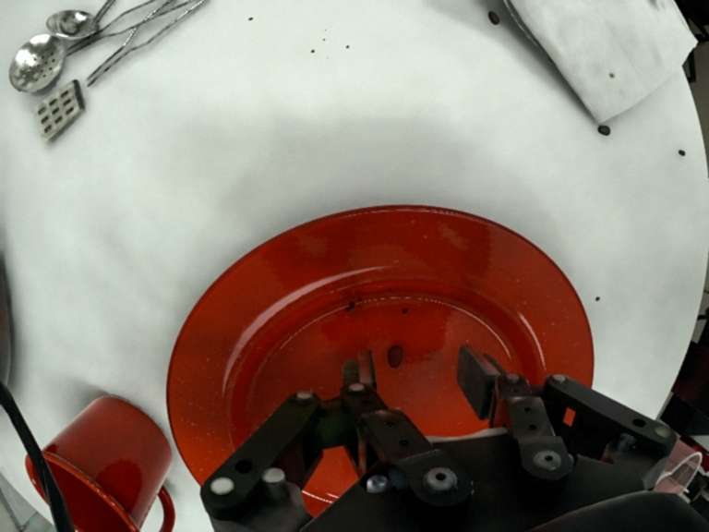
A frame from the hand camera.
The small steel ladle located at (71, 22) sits 0.126 metres from the camera.
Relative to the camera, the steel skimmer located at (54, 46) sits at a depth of 0.133 metres.
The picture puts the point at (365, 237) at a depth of 0.143 metres.
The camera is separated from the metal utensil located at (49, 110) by 0.141 metres.
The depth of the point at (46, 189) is 0.159 metres.
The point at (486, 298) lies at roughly 0.160 metres from the camera.
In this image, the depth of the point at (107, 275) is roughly 0.174 metres.
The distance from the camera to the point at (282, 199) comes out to 0.171 metres.
